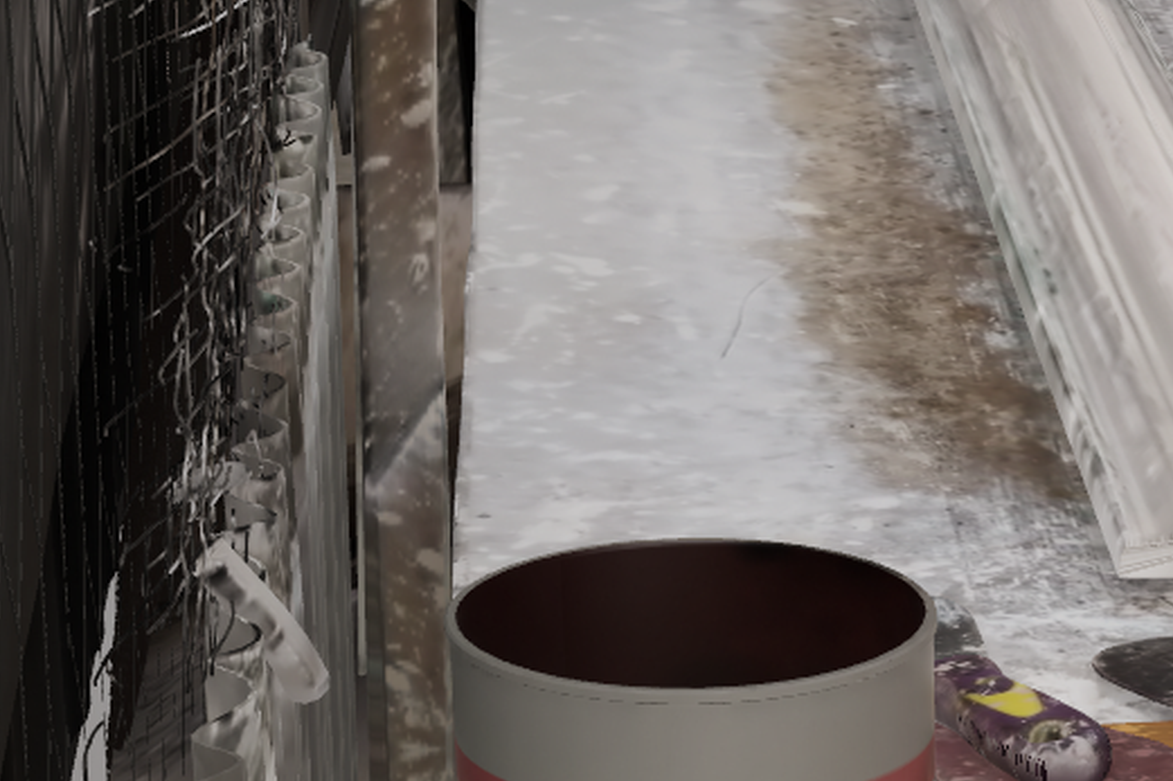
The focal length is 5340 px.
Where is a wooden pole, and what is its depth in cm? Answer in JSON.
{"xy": [404, 725], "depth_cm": 251.9}
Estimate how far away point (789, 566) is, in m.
1.92
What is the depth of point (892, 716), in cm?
180.7
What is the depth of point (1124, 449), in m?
2.23
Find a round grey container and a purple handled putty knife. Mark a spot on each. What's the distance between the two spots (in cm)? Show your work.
Round grey container: at (813, 770), depth ≈ 178.7 cm
Purple handled putty knife: at (1048, 725), depth ≈ 189.2 cm
Offset across the image ≈ 8.6 cm
Depth offset = 189.2 − 178.7 = 10.5 cm
Distance = √(offset across the image² + depth offset²) = √(8.6² + 10.5²) = 13.6 cm
